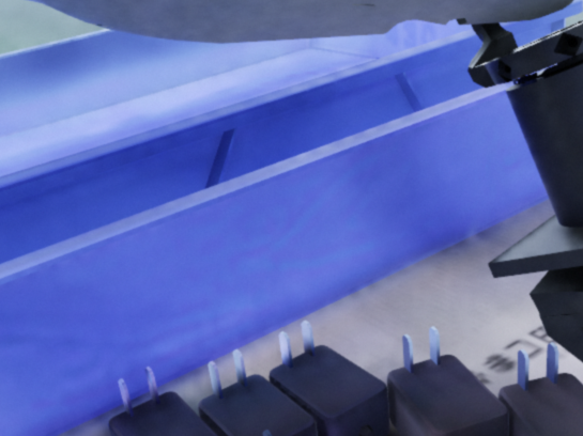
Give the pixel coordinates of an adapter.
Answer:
[569,418]

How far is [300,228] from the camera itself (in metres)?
0.426

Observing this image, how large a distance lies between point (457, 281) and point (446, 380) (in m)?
0.133

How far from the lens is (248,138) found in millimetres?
565

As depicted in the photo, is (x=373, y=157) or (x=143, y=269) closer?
(x=143, y=269)

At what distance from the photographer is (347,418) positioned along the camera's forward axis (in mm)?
319

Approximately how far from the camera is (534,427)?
0.297 meters

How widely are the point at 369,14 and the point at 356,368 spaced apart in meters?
0.157

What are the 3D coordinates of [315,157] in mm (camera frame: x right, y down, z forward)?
(13, -33, 428)

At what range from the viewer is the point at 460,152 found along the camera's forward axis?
48.7 centimetres

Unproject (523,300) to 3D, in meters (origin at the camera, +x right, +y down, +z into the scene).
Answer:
(0.126, 0.045, 0.428)

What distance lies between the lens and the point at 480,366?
37.9 cm

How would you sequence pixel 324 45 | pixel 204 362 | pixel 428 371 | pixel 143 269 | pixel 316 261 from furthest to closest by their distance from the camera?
pixel 324 45 → pixel 316 261 → pixel 204 362 → pixel 143 269 → pixel 428 371

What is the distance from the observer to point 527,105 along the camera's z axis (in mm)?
275

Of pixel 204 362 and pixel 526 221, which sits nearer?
pixel 204 362

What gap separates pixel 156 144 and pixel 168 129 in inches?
0.63

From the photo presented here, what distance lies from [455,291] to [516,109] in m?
0.180

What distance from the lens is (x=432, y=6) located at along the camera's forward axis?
0.854 ft
